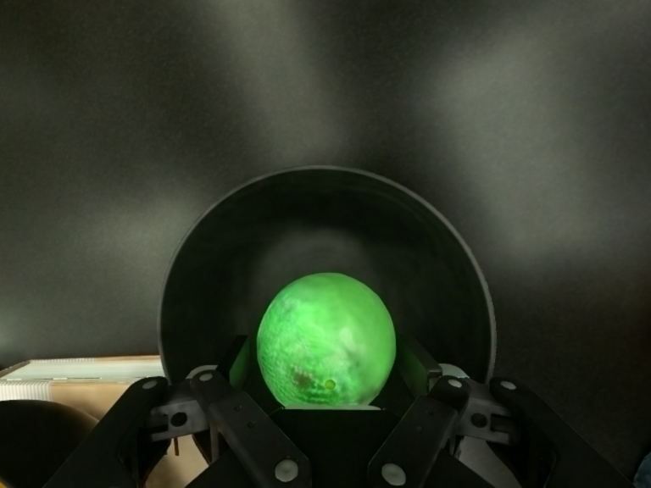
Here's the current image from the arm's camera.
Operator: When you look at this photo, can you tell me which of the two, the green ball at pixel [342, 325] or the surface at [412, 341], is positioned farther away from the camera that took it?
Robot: The surface at [412, 341] is farther.
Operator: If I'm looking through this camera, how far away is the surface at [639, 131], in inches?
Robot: Somewhere near 7.0 inches.
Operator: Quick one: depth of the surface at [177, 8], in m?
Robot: Close to 0.195 metres.
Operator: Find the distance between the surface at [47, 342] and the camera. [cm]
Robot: Depth: 21.5 centimetres.
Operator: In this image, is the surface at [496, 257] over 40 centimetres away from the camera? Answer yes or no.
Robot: no
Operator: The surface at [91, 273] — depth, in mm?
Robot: That's 209 millimetres.
